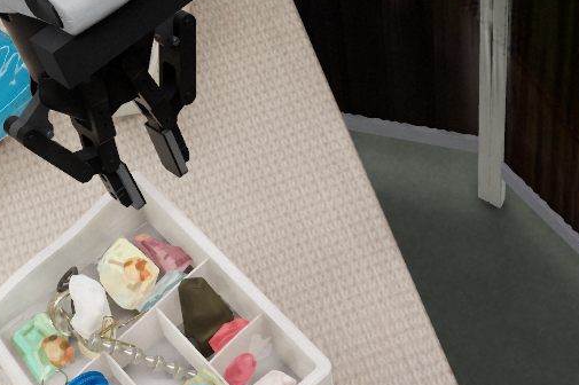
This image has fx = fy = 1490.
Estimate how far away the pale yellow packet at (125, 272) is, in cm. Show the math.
Physical size ≈ 3.6 cm
Edge pixels: (107, 292), (143, 254)
Size in the image = √((143 - 107)² + (292 - 254)²) = 52 px
Distance from the camera = focal length · physical size / size in the image = 1490 · 3.6 / 52 = 103.2 cm
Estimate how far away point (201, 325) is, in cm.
99.1
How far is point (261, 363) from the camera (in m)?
1.001
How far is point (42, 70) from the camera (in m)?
0.852
